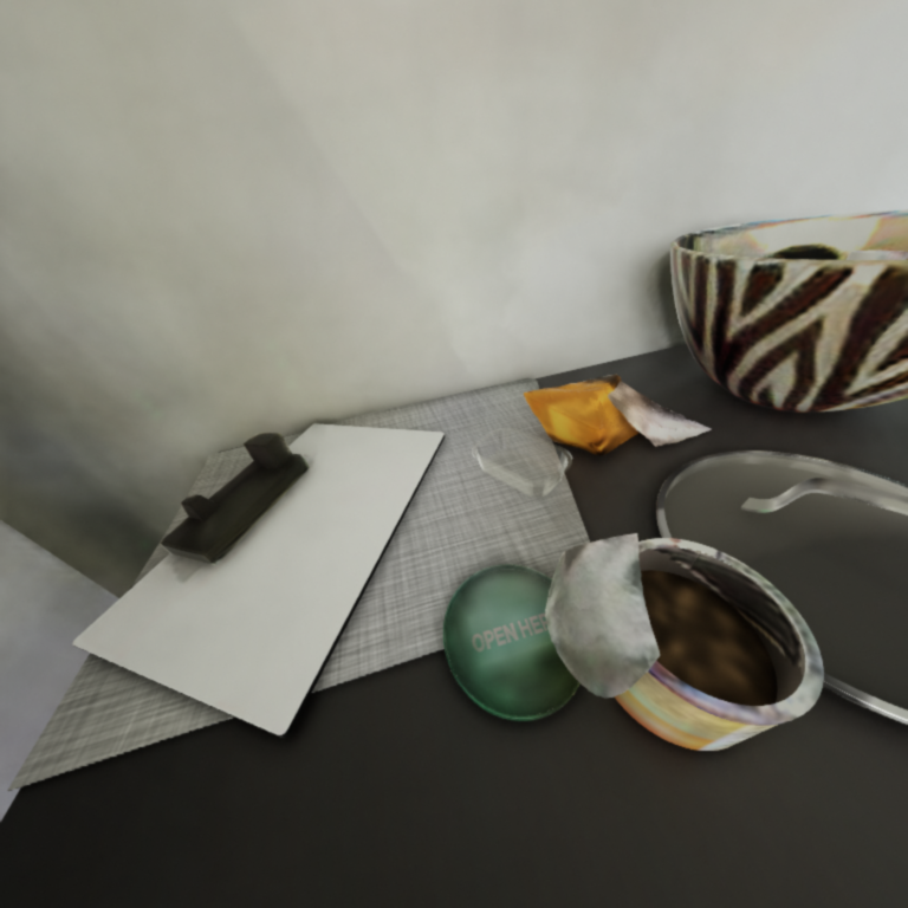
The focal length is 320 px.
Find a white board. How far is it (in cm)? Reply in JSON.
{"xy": [264, 634], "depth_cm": 22.2}
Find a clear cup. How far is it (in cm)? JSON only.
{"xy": [501, 456], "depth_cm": 34.9}
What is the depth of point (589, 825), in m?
0.14
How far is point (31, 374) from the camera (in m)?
0.35
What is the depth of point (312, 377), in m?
0.42
